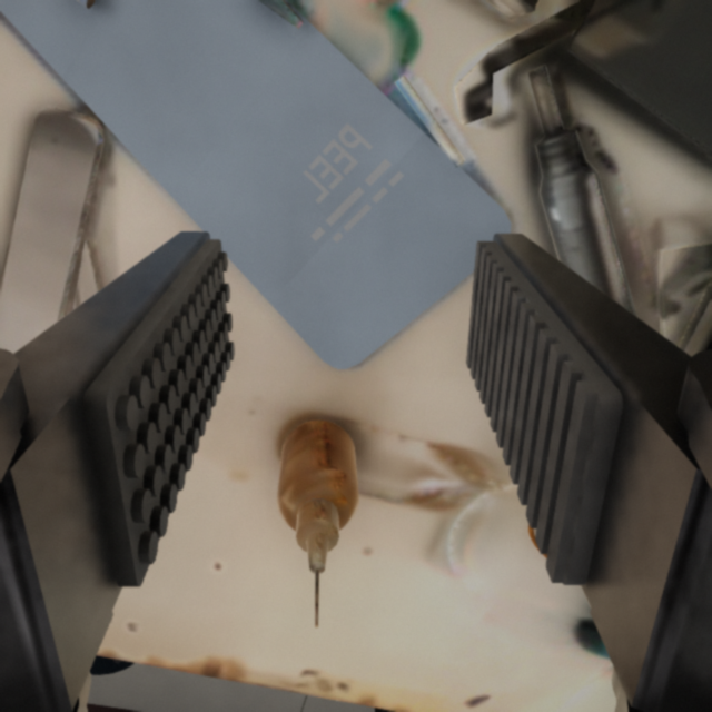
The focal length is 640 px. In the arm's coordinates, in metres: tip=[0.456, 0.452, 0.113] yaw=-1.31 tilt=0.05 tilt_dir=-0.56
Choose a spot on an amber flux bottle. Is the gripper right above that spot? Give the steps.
Amber flux bottle: at (322, 452)
Where the gripper would land: (340, 215)
Offset right in the picture ≈ -0.006 m
Offset up in the picture ≈ -0.066 m
Picture right, in the arm's axes = (cos(yaw), sin(yaw)) = (cos(-1.31), sin(-1.31)) = (0.258, -0.966)
Picture up, in the arm's axes = (-sin(yaw), cos(yaw)) = (0.966, 0.258)
Move = offset right × picture right + offset up × picture up = -0.006 × (0.258, -0.966) + (-0.066) × (0.966, 0.258) = (-0.065, -0.011) m
Goal = tip + move = (0.456, 0.452) + (-0.065, -0.011) = (0.391, 0.441) m
Length of the move = √((-0.065)² + (-0.011)²) = 0.066 m
Lined up (within 0.02 m)? 0.066 ≥ 0.02, so no
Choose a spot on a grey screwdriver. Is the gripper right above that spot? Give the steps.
Grey screwdriver: at (567, 167)
Where the gripper would land: (340, 215)
Offset right in the picture ≈ 0.060 m
Offset up in the picture ≈ 0.014 m
Picture right, in the arm's axes = (cos(yaw), sin(yaw)) = (cos(-1.31), sin(-1.31)) = (0.258, -0.966)
Picture up, in the arm's axes = (-sin(yaw), cos(yaw)) = (0.966, 0.258)
Move = offset right × picture right + offset up × picture up = 0.060 × (0.258, -0.966) + 0.014 × (0.966, 0.258) = (0.029, -0.054) m
Goal = tip + move = (0.456, 0.452) + (0.029, -0.054) = (0.485, 0.398) m
Length of the move = √(0.029² + (-0.054)²) = 0.061 m
Lined up (within 0.02 m)? 0.061 ≥ 0.02, so no
